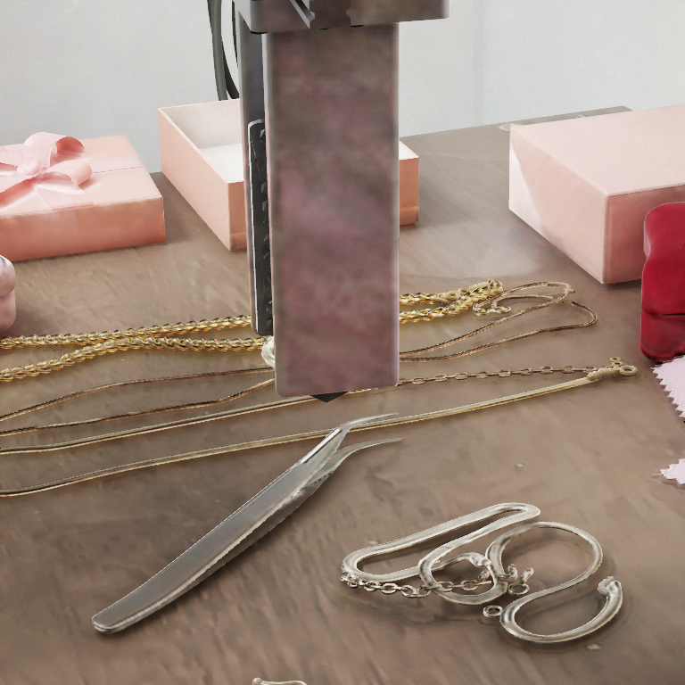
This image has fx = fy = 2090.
Q: Report the depth value at the gold curb necklace located at [54, 363]. Give it in meters. Just the number.
A: 0.600
Q: Distance between the flat gold snake necklace located at [628, 370] and the curved silver tweezers located at [267, 515] please
Give it in meters. Just the number.
A: 0.133
Q: What depth would a depth sensor at the camera report for the surface at [415, 160]? Give it in meters. Just the number.
A: 0.690
Q: What's the camera's distance to the peach gift box located at [53, 195]? Give it in meters. Just the number.
A: 0.686
Q: Which one is deeper in the image, the thin gold necklace located at [486, 309] or the silver flat chain located at [611, 606]?
A: thin gold necklace
Q: Which is nearest the camera out of the flat gold snake necklace located at [628, 370] and the curved silver tweezers located at [267, 515]?
A: curved silver tweezers
Q: Give me the range from the camera to the surface at [432, 457]. Give it in meters. Just the number.
A: 0.544
Q: Quick one: how much further out is the surface at [683, 220] than the surface at [253, 510]? Give it in meters. Just the number.
A: 0.101
